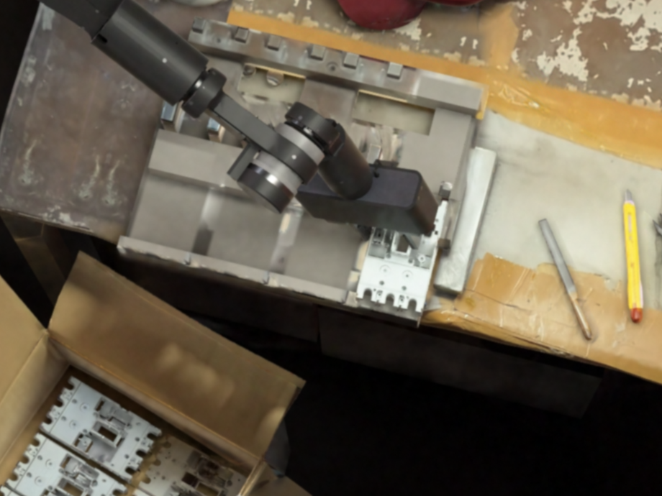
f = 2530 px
How far is the yellow utility knife at 637,302 from where the picture was taken, in feet? Answer: 9.4 feet
Please tell me the depth of the light grey block at 475,193 as seen from the camera. Report lengths in feet. Answer: 9.4 feet
distance from camera to the white plastic cover at 47,454, in feet? Answer: 10.2 feet
Depth estimate for pixel 544,359, please. Report lengths in feet. Answer: 10.7 feet
Say the depth of pixel 507,234. Report lengths in feet. Answer: 9.5 feet
Now find how far the yellow utility knife at 637,302 is from the light grey block at 475,193. Report lengths in feet. Answer: 0.7 feet
Along the viewing direction, how far away is pixel 58,137, in feet? Answer: 9.6 feet
From this vantage point, how far off is pixel 239,466, in feet? Answer: 10.2 feet
